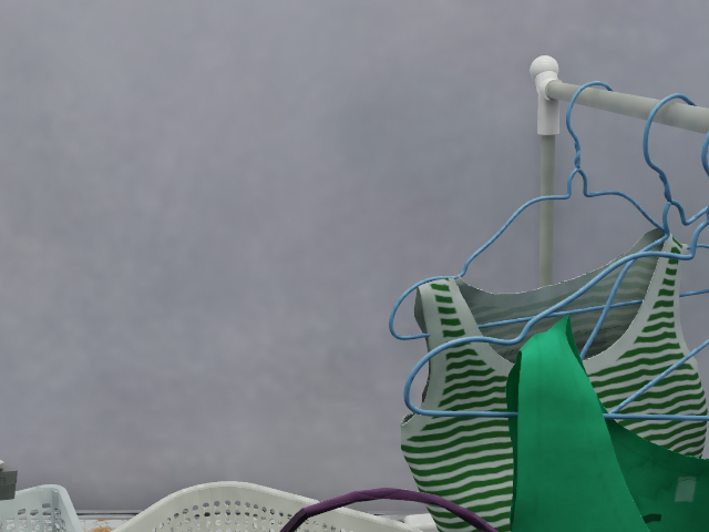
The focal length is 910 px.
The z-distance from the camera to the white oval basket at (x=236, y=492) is 110.3 centimetres.
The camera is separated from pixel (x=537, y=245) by 111.1 centimetres.
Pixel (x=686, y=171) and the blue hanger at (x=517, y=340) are 59.4 centimetres apart.
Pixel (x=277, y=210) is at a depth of 113.4 centimetres.
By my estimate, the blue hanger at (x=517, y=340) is 57.4 centimetres from the camera.
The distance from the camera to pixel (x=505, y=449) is 82.3 centimetres.
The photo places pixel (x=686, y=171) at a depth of 107.1 centimetres.
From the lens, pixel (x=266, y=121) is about 110.8 centimetres away.
